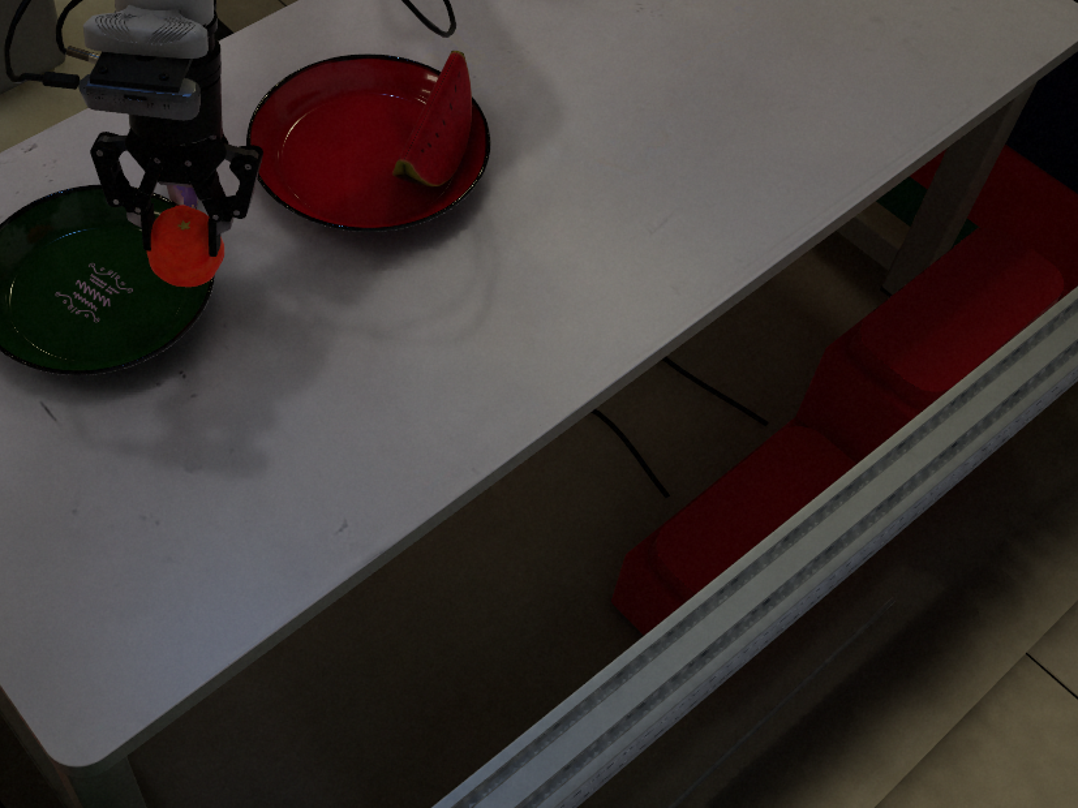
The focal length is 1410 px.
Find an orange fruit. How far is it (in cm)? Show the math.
Position in the image: (175, 237)
Opposite edges: (180, 286), (193, 208)
Apparent span = sqrt((193 - 180)^2 + (286 - 208)^2) = 79 px
Physical span: about 6.9 cm
Depth = focal length * physical span / apparent span = 1410 * 6.9 / 79 = 123.2 cm
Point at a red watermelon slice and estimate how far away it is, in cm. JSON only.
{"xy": [422, 163], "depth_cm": 135.9}
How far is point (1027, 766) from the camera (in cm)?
164.4
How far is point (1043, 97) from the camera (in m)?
1.780
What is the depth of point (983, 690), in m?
1.697
